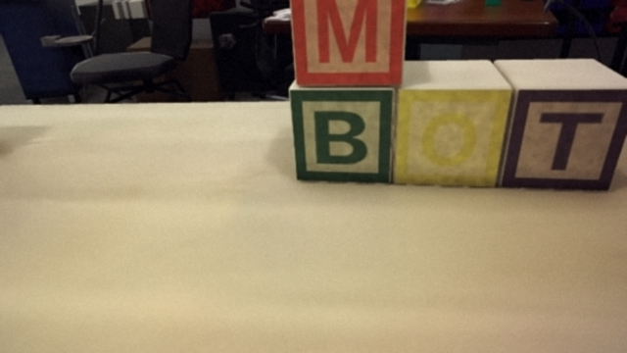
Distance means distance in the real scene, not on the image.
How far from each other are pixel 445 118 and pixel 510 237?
0.112ft

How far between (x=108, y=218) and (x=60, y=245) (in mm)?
14

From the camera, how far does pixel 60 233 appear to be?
0.111 meters

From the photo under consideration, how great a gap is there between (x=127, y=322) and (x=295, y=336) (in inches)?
1.31

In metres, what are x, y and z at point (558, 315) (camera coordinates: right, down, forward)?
(0.046, 0.026, 0.079)

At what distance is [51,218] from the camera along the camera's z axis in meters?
0.118

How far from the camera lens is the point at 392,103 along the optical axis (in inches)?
4.45

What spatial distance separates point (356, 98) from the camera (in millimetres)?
114

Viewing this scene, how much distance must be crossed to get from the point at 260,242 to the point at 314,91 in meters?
0.043

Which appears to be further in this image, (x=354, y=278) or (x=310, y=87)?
(x=310, y=87)

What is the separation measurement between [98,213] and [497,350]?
0.342 ft

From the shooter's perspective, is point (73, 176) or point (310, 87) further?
point (73, 176)

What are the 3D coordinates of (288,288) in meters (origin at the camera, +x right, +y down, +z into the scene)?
(-0.005, 0.023, 0.089)

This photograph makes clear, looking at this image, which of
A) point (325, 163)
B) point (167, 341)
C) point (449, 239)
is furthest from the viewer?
point (325, 163)

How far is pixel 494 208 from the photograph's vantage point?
11.1cm

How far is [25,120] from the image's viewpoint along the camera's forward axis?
0.627ft

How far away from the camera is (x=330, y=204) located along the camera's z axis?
0.384 ft

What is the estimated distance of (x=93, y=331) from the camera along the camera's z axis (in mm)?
81

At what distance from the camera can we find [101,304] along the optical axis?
88 mm

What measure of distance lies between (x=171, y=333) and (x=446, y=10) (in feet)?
3.680

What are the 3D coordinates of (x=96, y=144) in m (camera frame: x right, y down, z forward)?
(-0.083, -0.012, 0.162)

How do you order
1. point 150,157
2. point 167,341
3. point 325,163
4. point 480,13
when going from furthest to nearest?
point 480,13
point 150,157
point 325,163
point 167,341

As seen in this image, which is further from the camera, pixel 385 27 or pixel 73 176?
pixel 73 176
